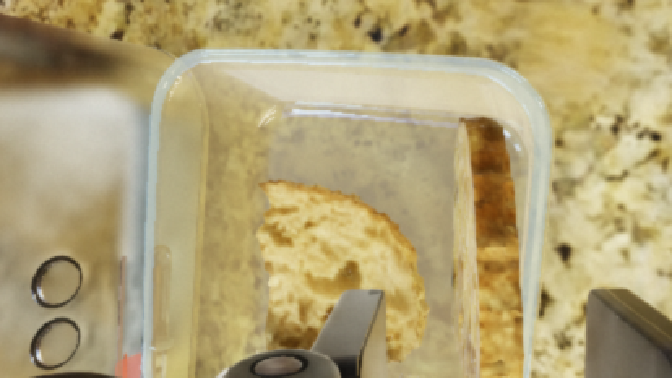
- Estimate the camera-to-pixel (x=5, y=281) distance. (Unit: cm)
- About 22.2 centimetres
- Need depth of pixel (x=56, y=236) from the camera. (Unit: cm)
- About 23.6 centimetres
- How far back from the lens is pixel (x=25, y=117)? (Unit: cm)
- About 22.2 centimetres
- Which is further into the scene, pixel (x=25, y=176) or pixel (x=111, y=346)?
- Pixel (x=111, y=346)
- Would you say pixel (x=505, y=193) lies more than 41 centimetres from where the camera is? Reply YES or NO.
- NO
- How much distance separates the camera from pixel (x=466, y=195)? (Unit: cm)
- About 19.5 centimetres
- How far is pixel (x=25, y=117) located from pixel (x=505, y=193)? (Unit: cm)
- About 16.3 centimetres
